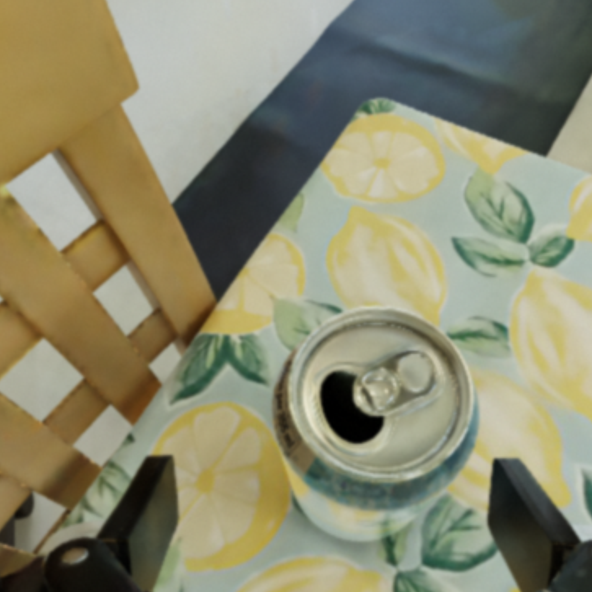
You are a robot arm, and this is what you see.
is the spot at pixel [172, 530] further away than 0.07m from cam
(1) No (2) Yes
2
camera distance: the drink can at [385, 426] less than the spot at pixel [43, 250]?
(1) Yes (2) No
1
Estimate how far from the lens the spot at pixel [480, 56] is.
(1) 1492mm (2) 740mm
1
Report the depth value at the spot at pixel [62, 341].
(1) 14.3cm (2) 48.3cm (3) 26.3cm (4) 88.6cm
3
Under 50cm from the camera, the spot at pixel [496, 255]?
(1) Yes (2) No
1
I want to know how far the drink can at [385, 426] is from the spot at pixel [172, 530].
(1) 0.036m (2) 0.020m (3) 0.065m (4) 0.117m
3
